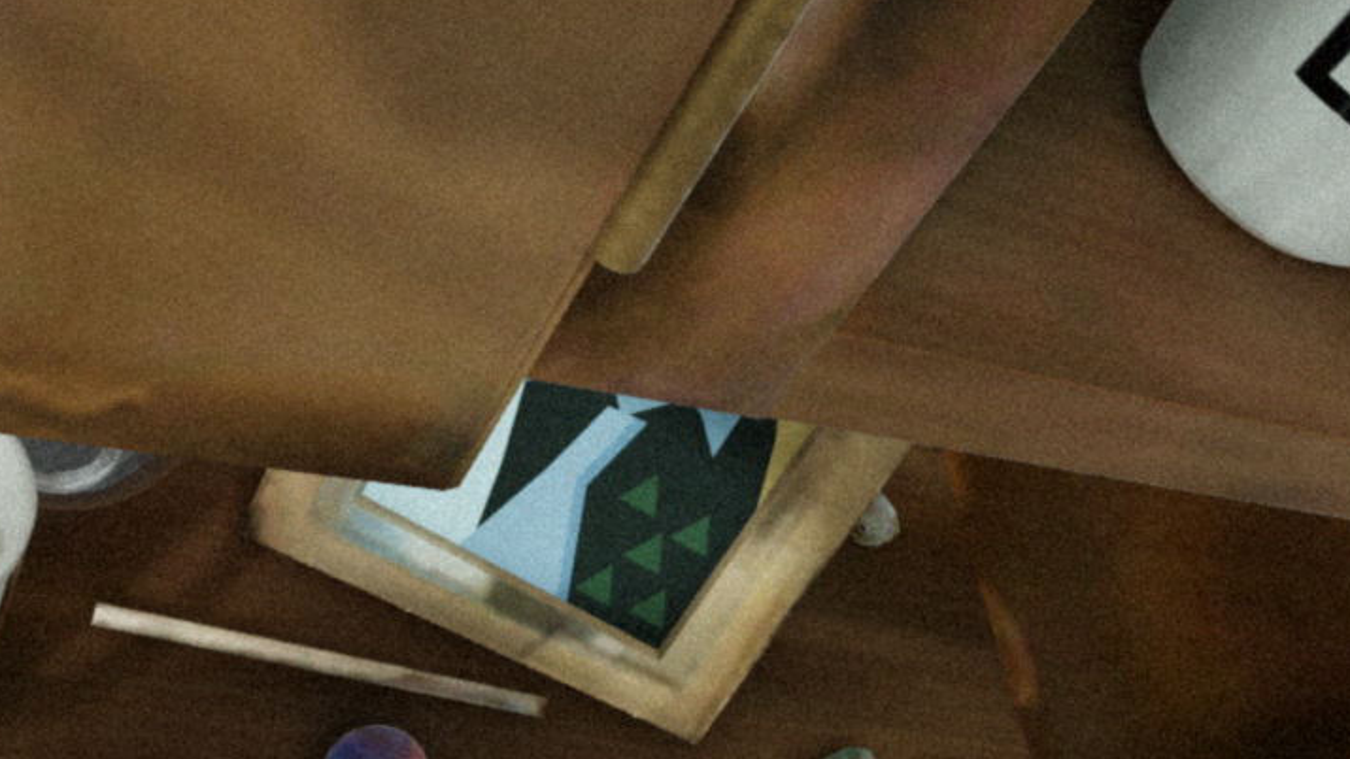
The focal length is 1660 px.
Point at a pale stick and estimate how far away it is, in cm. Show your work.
Location: (376, 673)
Endpoints: (94, 613), (545, 708)
Apparent size = √((545 - 94)² + (708 - 613)²) = 461 px
True size ≈ 14.4 cm
Distance = focal length × true size / apparent size = 1660 × 14.4 / 461 = 51.9 cm
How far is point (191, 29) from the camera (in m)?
0.12
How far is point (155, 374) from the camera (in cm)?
15.2
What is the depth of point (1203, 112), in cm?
26.2
